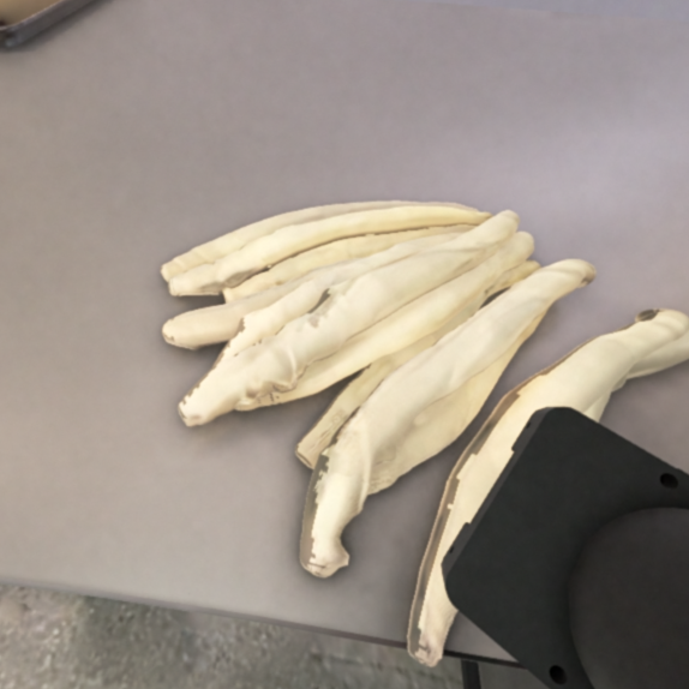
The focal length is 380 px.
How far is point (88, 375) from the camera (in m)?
0.310
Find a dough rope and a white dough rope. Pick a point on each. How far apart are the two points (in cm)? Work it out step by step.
Dough rope: pixel (399, 327), depth: about 30.6 cm
White dough rope: pixel (387, 283), depth: about 30.5 cm
Offset in the image plane: about 3.6 cm
Depth offset = 30.6 - 30.5 = 0.1 cm
Distance = sqrt(offset in the image plane^2 + depth offset^2) = sqrt(3.6^2 + 0.1^2) = 3.6 cm
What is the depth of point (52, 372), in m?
0.310
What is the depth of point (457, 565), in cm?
10.8
